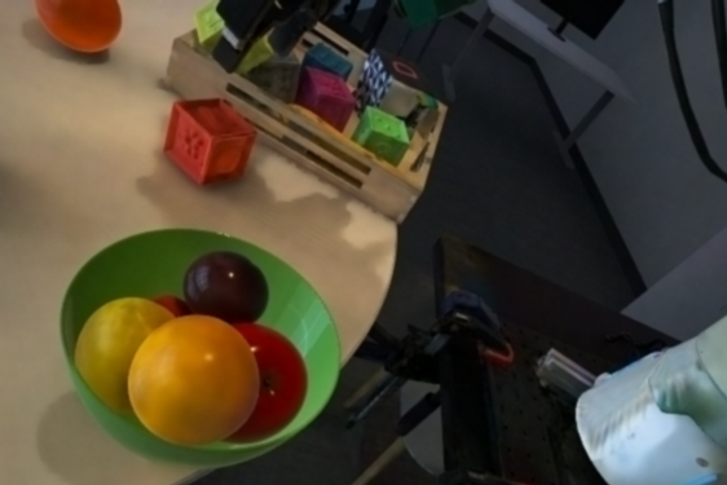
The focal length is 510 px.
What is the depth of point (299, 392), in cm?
30.4
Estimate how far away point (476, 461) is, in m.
0.496
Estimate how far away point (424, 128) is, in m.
0.785
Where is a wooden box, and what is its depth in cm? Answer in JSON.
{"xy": [391, 188], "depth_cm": 58.4}
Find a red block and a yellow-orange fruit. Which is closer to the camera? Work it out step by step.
Red block: pixel (219, 151), depth ~ 46.8 cm
Yellow-orange fruit: pixel (210, 375), depth ~ 22.4 cm
Depths: 22.4 < 46.8
Closer: yellow-orange fruit
